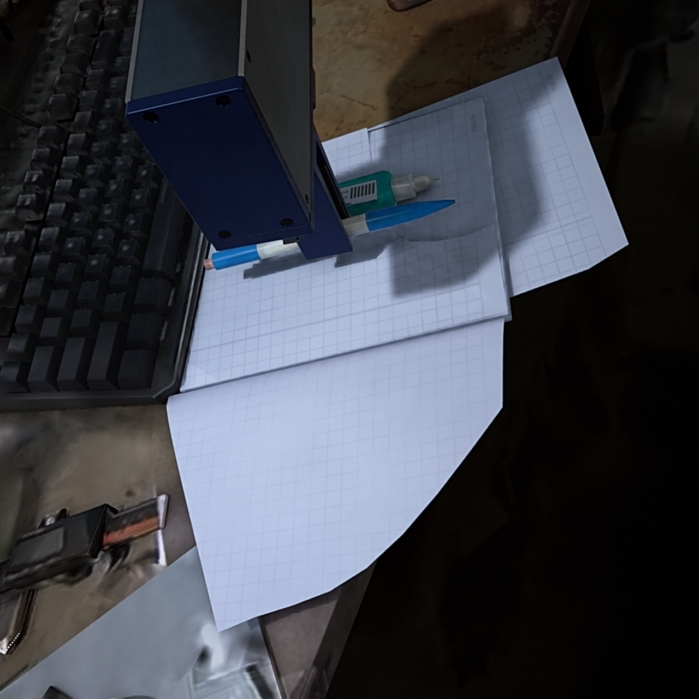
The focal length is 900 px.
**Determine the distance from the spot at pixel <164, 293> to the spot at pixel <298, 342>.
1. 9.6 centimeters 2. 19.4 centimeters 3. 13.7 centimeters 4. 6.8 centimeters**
1

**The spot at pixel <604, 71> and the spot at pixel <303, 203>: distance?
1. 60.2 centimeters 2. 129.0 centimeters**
2

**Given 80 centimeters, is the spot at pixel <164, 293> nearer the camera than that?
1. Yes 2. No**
1

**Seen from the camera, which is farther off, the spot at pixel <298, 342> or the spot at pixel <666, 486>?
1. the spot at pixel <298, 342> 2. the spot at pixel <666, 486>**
2

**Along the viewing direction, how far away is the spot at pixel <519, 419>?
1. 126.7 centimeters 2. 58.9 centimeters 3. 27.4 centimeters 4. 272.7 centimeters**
1

